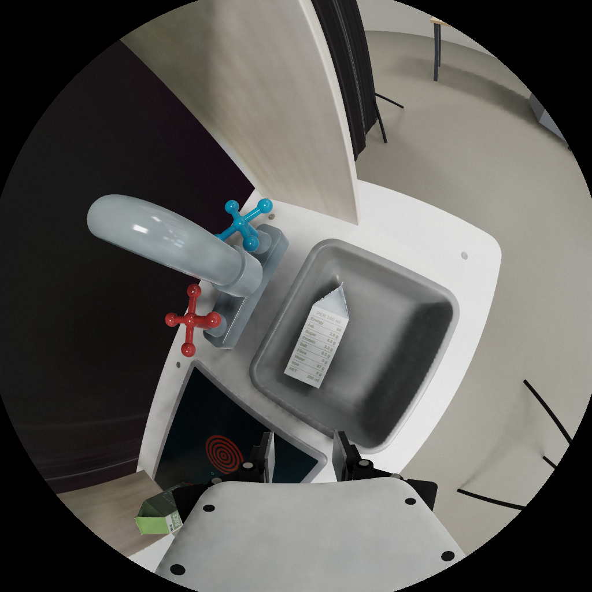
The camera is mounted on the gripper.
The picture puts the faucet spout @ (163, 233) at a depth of 5cm.
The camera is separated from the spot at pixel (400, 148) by 104cm.
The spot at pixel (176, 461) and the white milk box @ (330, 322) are 28cm apart.
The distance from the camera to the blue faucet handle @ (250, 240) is 15cm.
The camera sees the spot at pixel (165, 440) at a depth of 21cm.
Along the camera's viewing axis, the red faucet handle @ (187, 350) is 15cm out.
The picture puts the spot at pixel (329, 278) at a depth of 24cm.
